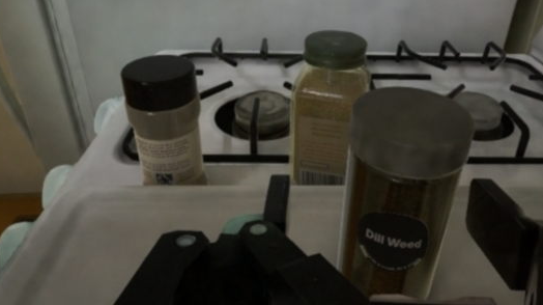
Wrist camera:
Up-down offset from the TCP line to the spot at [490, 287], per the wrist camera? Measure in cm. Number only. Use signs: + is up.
-5.7

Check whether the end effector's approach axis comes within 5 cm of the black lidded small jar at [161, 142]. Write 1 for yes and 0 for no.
0

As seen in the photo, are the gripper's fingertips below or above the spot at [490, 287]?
above

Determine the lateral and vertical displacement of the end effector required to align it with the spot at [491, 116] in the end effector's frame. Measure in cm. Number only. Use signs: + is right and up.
17.0, -4.4

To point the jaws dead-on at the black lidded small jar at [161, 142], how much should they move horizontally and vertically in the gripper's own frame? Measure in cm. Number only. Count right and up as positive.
-11.6, -1.1

